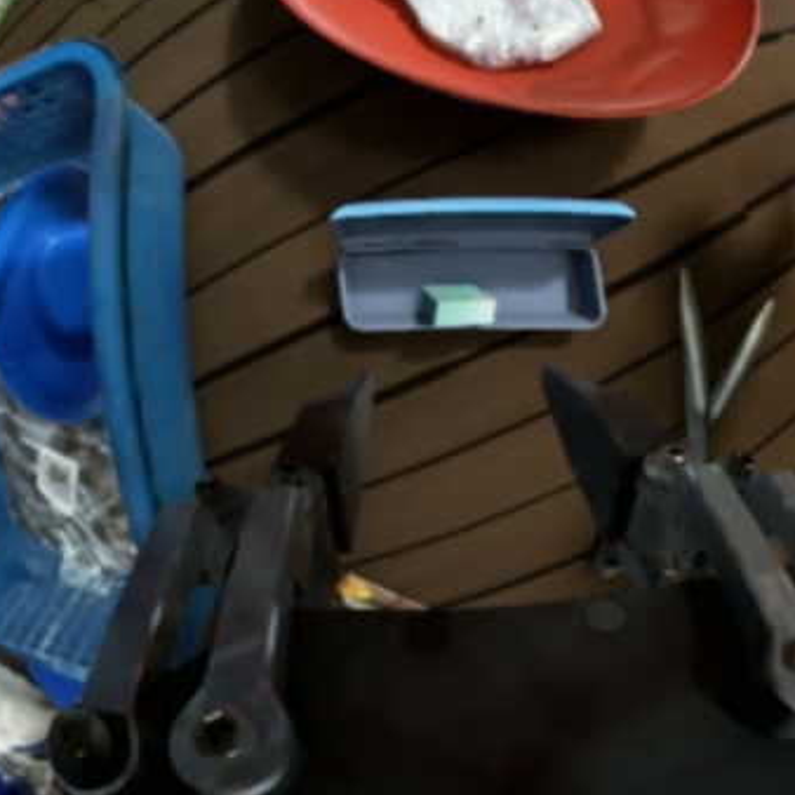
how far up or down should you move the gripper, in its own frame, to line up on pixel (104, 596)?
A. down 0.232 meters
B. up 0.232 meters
A
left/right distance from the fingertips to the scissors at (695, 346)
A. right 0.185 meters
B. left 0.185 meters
A
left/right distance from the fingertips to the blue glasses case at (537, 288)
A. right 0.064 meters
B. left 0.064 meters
A
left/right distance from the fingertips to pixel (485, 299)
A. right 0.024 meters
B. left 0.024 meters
A
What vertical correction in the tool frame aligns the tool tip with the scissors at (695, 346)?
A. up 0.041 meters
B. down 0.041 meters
B
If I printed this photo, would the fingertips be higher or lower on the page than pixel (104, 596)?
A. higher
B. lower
A
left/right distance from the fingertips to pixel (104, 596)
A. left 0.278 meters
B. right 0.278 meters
A
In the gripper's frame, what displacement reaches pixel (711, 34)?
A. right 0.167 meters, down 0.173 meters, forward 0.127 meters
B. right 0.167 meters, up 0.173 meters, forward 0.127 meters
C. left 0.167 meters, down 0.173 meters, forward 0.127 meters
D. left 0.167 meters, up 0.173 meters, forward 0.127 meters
B
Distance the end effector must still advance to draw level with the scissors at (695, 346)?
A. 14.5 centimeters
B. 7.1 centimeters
A
